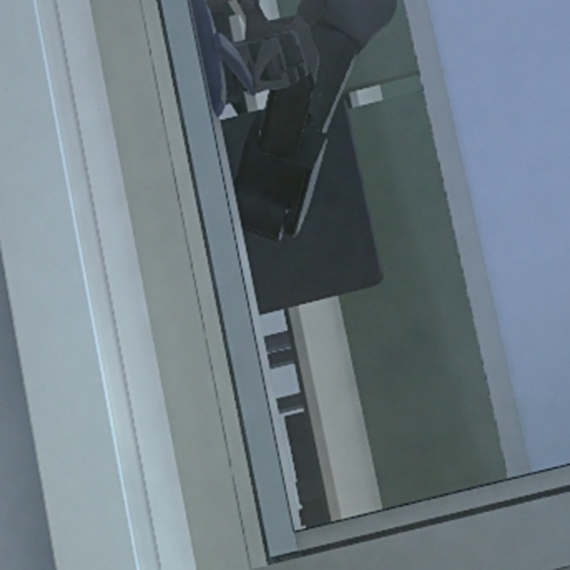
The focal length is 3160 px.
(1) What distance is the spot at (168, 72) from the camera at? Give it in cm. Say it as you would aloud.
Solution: Four hundred two centimetres
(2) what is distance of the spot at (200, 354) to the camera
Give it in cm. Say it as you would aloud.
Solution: Three hundred ninety centimetres
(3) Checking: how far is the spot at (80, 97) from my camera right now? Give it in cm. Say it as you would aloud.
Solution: Three hundred ninety-three centimetres
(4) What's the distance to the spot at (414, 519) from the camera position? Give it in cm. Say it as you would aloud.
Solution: Three hundred seventy-seven centimetres
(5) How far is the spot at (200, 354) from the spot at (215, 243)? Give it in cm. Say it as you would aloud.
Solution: Fourteen centimetres
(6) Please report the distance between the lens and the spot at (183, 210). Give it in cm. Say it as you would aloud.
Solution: Three hundred ninety-six centimetres
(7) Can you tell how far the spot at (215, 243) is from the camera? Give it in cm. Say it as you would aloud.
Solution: Three hundred ninety-three centimetres
